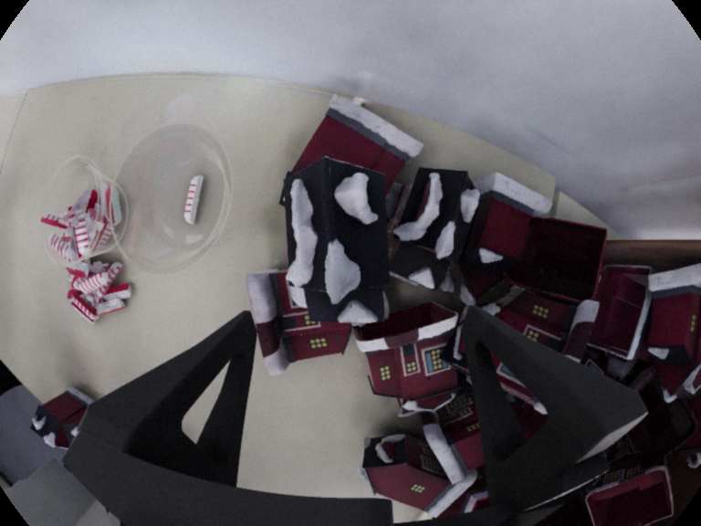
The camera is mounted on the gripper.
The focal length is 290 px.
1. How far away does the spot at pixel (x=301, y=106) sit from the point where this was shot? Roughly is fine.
approx. 28 cm
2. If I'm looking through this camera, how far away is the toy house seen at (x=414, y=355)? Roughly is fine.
approx. 24 cm
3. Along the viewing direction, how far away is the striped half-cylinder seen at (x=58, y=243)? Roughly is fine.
approx. 21 cm
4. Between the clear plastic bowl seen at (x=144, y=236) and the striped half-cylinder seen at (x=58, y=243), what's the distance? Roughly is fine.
approx. 12 cm
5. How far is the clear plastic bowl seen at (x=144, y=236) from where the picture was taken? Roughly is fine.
approx. 25 cm
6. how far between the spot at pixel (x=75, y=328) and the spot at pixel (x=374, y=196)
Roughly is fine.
approx. 45 cm
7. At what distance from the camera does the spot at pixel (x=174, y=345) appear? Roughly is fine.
approx. 28 cm
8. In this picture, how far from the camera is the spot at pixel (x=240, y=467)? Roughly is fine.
approx. 30 cm
